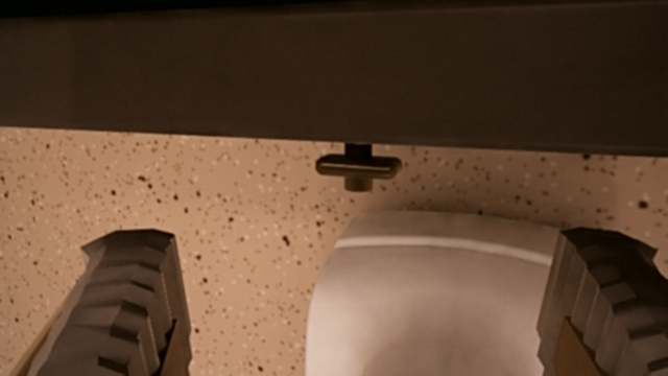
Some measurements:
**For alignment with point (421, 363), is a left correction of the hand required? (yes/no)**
no

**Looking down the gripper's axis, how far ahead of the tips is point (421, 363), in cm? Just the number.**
25.5

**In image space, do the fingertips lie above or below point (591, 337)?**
above

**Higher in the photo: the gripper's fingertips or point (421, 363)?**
the gripper's fingertips

